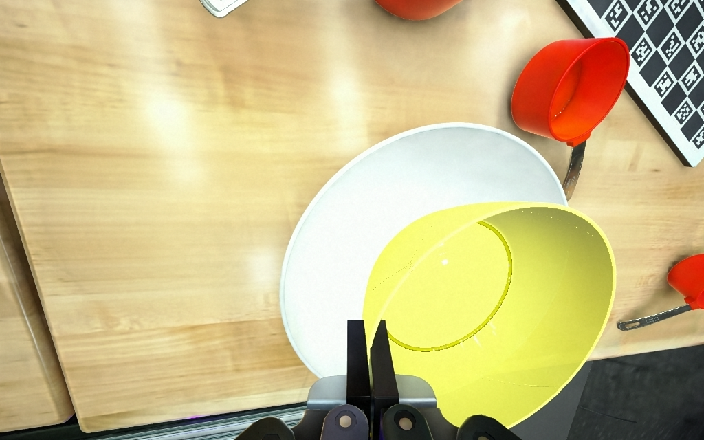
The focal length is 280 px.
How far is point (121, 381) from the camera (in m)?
0.217
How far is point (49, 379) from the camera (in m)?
0.205
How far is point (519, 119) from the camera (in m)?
0.205
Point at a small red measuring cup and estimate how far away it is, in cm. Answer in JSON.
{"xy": [692, 280], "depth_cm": 29.4}
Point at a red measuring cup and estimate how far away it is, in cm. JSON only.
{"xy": [559, 96], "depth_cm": 21.4}
